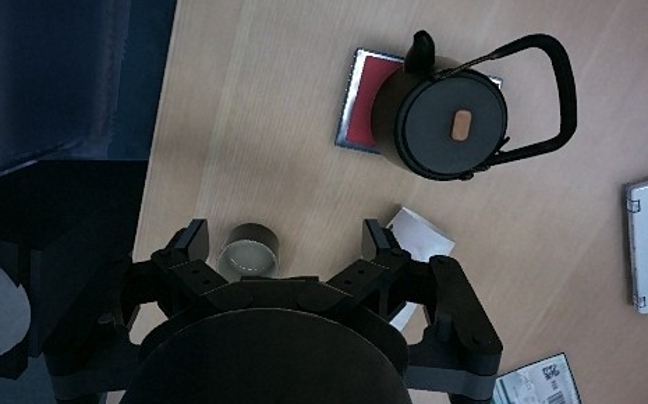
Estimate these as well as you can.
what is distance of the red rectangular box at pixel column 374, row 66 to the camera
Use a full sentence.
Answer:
The red rectangular box at pixel column 374, row 66 has a depth from the camera of 30.4 cm.
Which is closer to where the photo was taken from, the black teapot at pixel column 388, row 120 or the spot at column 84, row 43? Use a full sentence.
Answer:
Comparing how far the black teapot at pixel column 388, row 120 and the spot at column 84, row 43 are from the camera, the nearer is the black teapot at pixel column 388, row 120.
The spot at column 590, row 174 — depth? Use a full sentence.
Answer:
The depth of the spot at column 590, row 174 is 36.5 cm.
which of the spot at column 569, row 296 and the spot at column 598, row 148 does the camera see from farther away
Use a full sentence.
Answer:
As for the spot at column 569, row 296 and the spot at column 598, row 148, the farther away is the spot at column 569, row 296.
